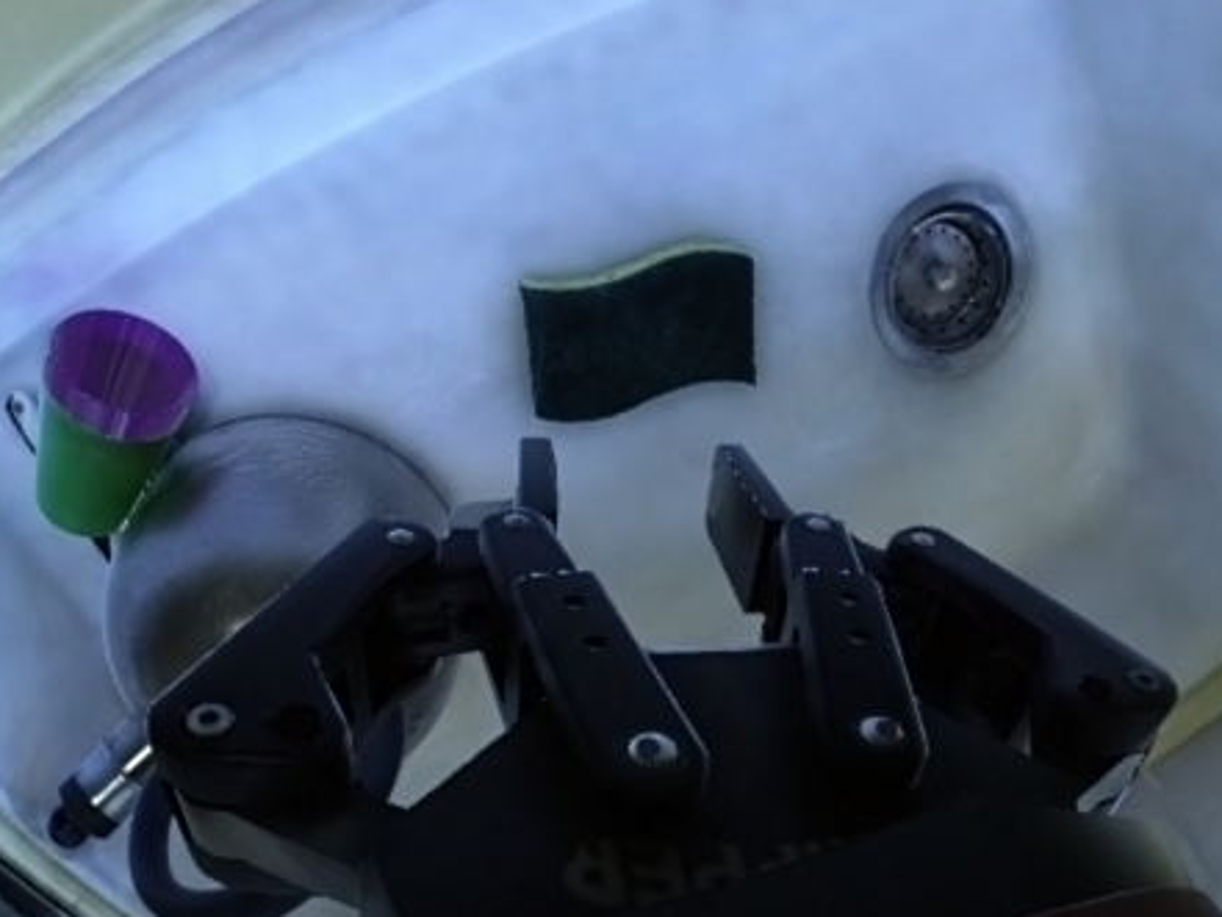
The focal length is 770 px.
The breadth of the sponge near (588, 358) is about 67 millimetres.
Along its longest axis, the sponge near (588, 358) measures 111 millimetres.
